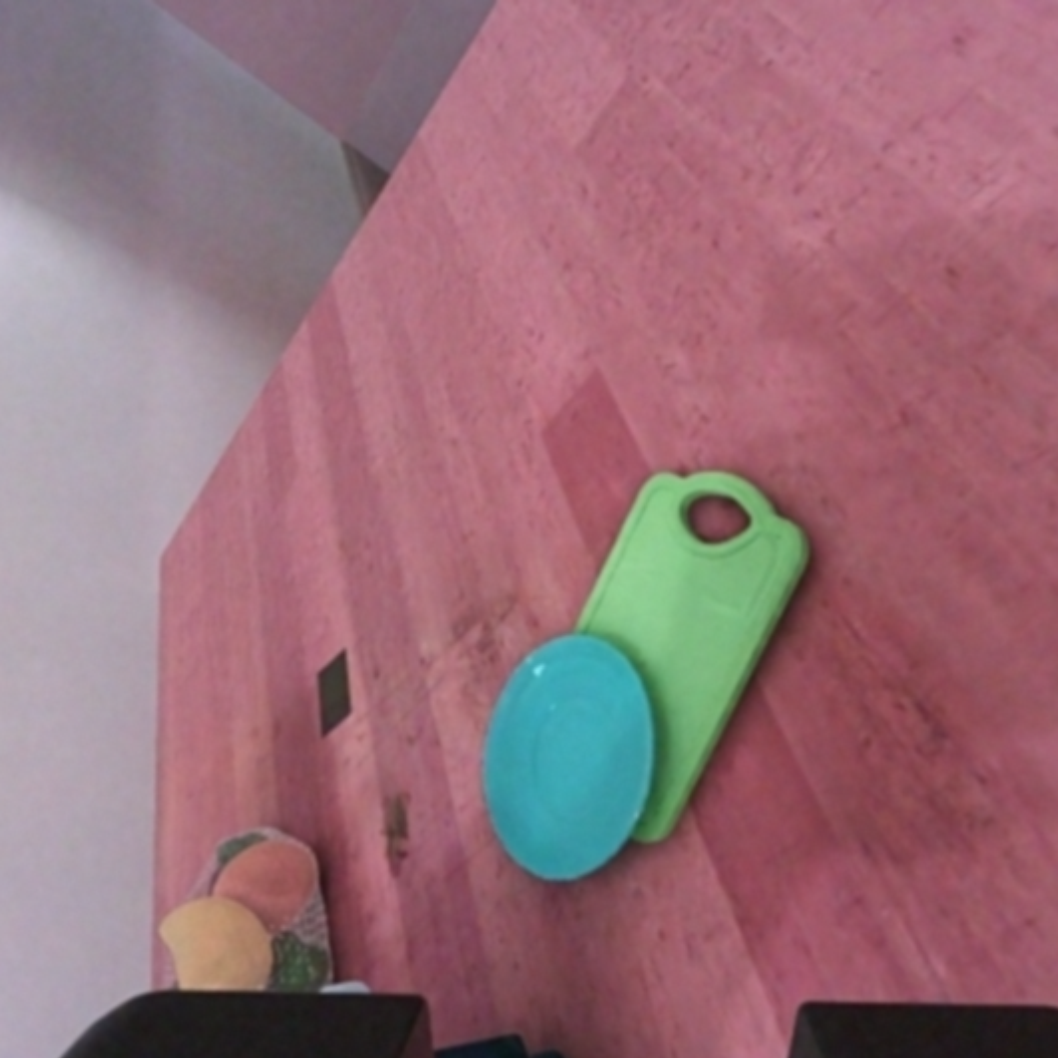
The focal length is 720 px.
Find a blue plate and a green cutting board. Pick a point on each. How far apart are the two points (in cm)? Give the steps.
Blue plate: pixel (580, 768), depth ≈ 29.5 cm
Green cutting board: pixel (682, 598), depth ≈ 28.0 cm
Difference across the image ≈ 8.0 cm
Depth difference = 29.5 - 28.0 = 1.5 cm
Straight-line distance = √(difference across the image² + depth difference²) = √(8.0² + 1.5²) = 8.1 cm
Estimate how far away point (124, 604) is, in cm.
87.3
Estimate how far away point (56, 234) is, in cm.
117.6
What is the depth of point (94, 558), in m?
0.881
